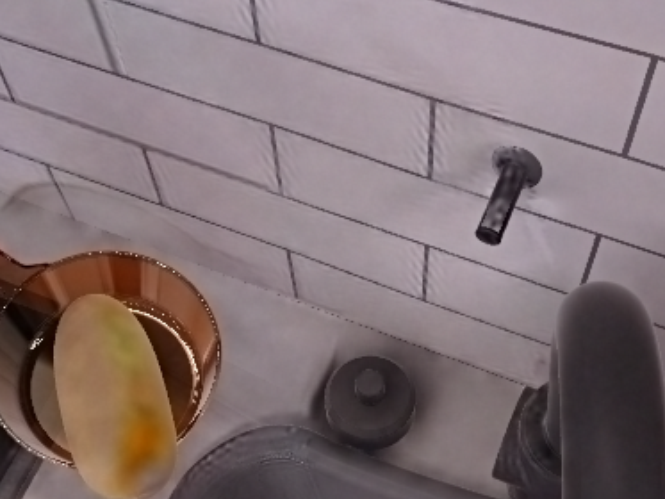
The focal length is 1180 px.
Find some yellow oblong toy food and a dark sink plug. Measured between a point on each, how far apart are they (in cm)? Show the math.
Yellow oblong toy food: at (138, 458), depth ~ 36.6 cm
Dark sink plug: at (369, 398), depth ~ 40.1 cm
Offset in the image plane ~ 7.6 cm
Depth offset = 40.1 - 36.6 = 3.5 cm
Total distance = sqrt(offset in the image plane**2 + depth offset**2) = sqrt(7.6**2 + 3.5**2) = 8.4 cm
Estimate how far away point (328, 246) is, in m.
0.395
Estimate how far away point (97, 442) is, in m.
0.370
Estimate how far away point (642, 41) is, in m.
0.252
